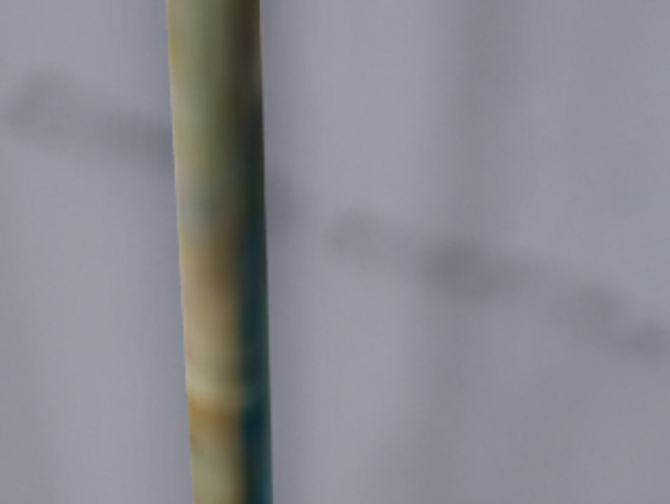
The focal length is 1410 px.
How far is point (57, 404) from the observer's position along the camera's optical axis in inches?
4.38

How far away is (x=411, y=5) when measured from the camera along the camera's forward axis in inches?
3.95

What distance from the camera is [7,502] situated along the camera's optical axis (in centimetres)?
11.4

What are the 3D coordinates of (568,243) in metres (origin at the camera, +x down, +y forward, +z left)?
(-0.001, 0.106, -0.018)

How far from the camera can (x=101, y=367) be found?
4.34 inches

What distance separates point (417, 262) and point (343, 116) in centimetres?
1.3

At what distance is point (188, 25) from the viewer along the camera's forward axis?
7.3 centimetres

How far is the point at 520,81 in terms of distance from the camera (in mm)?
102

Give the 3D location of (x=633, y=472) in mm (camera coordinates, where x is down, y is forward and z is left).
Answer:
(18, 112, -24)

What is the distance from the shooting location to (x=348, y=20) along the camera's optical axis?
0.101 m

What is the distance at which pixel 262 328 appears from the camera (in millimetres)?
82

